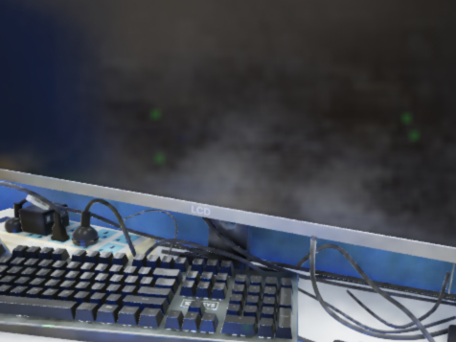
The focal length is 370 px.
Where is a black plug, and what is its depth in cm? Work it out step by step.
Location: (79, 239)
Edge pixels: (85, 211), (85, 246)
Span in the image = 246 - 211 = 35 px
Actual span ≈ 5.1 cm
Depth = focal length · actual span / span in the image = 370 · 5.1 / 35 = 53.9 cm
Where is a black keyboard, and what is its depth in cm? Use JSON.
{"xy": [123, 307], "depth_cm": 41.0}
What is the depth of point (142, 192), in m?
0.441
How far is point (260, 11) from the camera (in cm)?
34.3
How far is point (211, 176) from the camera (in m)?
0.408
